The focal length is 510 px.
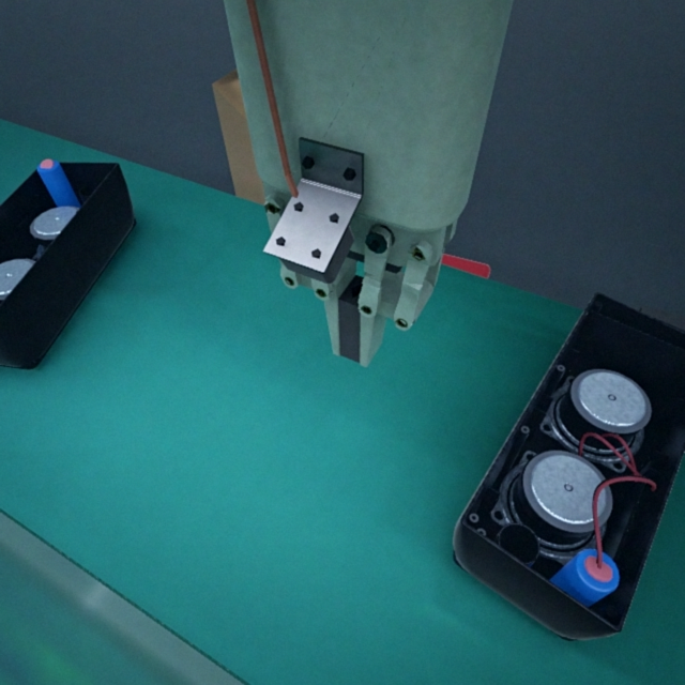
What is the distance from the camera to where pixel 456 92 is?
0.520ft

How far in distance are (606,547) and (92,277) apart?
0.49 meters

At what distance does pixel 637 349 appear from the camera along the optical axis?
0.38m

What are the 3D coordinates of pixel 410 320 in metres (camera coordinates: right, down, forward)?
(0.033, -0.011, 0.247)

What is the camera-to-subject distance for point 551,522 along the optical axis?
0.30 metres

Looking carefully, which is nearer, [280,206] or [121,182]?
[280,206]

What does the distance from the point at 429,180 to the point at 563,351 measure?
21.7 cm

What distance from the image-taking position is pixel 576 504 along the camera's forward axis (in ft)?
1.01

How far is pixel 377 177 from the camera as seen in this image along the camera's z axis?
0.627ft

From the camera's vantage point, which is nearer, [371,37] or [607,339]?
[371,37]

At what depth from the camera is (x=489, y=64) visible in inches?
6.22

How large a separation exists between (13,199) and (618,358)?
57.2cm

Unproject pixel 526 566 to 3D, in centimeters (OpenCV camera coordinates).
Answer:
(9.6, 11.7, 26.5)

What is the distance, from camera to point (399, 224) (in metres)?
0.20

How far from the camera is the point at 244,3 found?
166 millimetres

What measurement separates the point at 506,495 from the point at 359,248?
212 millimetres
